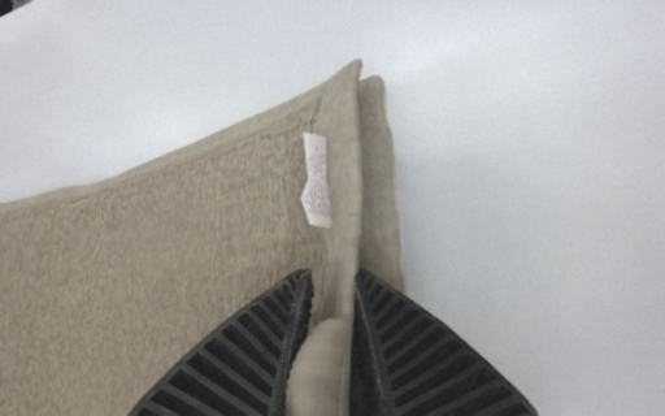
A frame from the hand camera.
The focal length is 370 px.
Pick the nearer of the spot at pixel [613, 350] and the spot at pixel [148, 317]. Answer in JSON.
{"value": "spot at pixel [613, 350]"}
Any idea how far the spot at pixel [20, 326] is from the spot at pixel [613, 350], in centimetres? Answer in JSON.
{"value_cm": 28.5}
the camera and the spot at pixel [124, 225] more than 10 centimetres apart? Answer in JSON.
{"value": true}
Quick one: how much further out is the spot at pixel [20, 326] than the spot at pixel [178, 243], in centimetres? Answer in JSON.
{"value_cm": 4.1}
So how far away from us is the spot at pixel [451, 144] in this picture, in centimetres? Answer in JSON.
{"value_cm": 16.9}
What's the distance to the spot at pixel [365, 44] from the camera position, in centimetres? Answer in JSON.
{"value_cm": 20.1}
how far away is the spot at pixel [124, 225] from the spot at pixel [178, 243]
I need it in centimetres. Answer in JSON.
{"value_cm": 4.7}
